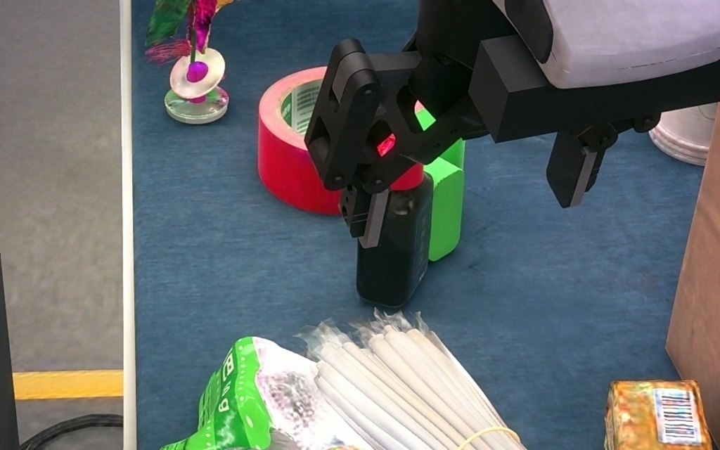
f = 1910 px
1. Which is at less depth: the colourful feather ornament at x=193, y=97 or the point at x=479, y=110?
the point at x=479, y=110
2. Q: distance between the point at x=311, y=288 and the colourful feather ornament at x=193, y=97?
7.4 inches
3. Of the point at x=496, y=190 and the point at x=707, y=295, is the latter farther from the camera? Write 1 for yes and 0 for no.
0
